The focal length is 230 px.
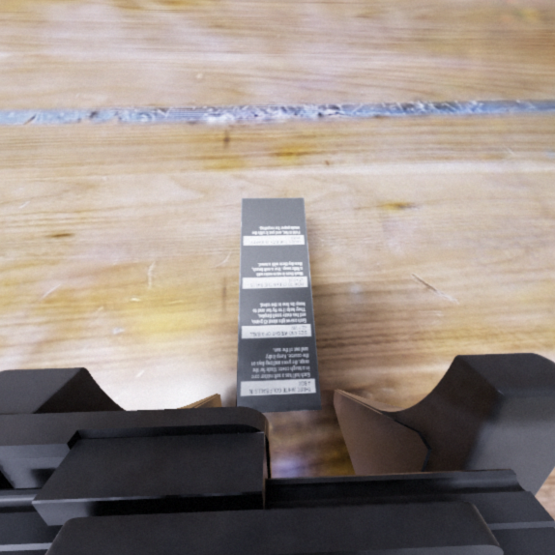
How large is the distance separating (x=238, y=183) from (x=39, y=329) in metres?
0.187

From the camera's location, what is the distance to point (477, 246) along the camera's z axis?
0.195m

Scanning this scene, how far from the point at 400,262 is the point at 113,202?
25.1cm

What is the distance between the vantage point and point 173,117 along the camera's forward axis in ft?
0.759

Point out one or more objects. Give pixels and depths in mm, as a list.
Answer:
- golf ball box (281,233): 147 mm

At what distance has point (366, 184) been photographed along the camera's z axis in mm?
212

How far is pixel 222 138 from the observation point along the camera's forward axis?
0.736 ft

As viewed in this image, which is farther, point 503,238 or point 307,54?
point 307,54

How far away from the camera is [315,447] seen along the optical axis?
0.149 meters

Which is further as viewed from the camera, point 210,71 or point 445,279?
point 210,71

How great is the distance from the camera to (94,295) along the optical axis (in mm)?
175

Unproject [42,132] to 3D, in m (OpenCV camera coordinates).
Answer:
(-0.229, -0.143, 0.221)

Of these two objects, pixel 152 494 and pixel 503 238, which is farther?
pixel 503 238

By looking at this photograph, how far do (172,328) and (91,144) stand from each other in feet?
0.659

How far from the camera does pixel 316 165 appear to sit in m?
0.217

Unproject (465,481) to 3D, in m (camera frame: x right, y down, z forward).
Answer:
(0.029, 0.031, 0.036)

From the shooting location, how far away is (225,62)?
0.259 m

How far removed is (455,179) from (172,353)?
291mm
